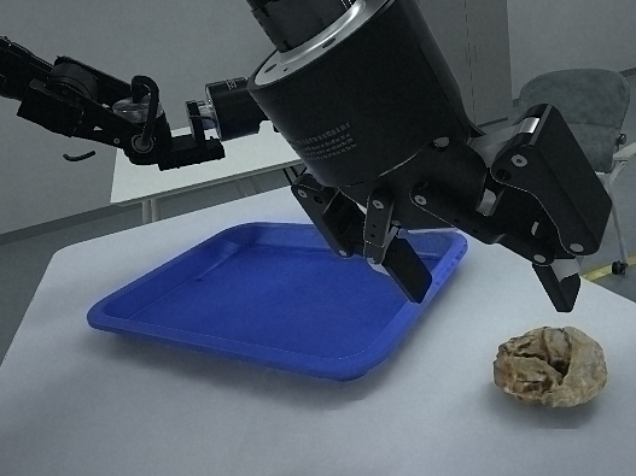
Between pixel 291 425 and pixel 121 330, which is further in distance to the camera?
pixel 121 330

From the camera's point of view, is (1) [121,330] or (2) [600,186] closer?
(2) [600,186]

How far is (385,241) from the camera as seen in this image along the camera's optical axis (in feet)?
0.892

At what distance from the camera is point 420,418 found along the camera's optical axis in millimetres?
387

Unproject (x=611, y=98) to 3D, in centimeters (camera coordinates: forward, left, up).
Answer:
(186.2, -110.3, 52.7)

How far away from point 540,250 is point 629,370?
0.806 ft

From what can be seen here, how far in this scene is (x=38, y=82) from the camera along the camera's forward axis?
1.899 feet

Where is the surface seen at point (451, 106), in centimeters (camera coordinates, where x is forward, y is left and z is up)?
(19.9, -5.3, 5.2)

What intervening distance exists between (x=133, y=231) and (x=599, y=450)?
2.826 feet

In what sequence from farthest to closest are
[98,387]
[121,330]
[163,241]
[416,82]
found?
[163,241] > [121,330] > [98,387] > [416,82]

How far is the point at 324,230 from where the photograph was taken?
0.295 m

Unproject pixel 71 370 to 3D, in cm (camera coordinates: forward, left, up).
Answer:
(56.3, 25.3, -13.7)

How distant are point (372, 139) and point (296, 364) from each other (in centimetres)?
27.9

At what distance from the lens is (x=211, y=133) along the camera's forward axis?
205.7 cm

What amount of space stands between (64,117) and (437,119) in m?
0.508

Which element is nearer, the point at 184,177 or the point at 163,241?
the point at 163,241

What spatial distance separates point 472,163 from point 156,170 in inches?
56.52

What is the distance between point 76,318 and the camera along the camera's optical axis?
682mm

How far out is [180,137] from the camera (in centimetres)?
70.0

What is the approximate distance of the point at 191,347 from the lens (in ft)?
1.637

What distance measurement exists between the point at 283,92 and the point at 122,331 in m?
0.440

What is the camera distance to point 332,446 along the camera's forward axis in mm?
381

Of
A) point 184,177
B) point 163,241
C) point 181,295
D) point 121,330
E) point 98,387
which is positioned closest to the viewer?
point 98,387
